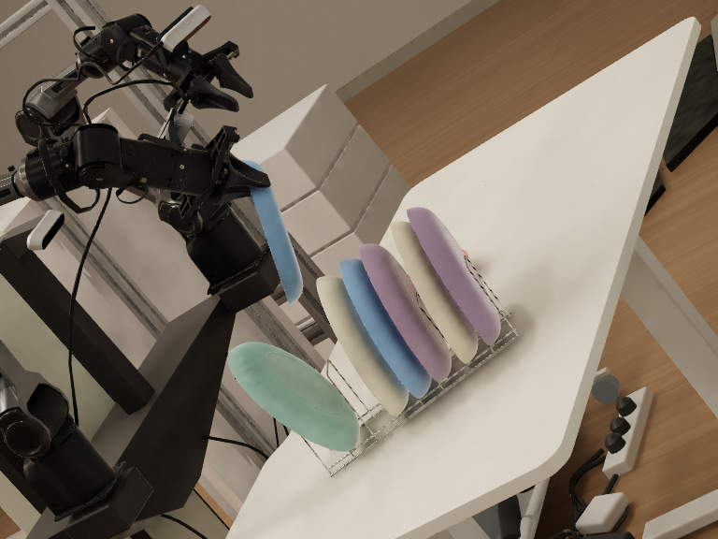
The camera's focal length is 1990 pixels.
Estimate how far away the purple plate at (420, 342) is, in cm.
246.5
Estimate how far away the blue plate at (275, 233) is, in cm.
269.3
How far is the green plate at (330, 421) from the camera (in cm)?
249.4
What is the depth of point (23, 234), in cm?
277.1
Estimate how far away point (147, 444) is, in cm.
282.0
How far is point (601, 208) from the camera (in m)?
2.640
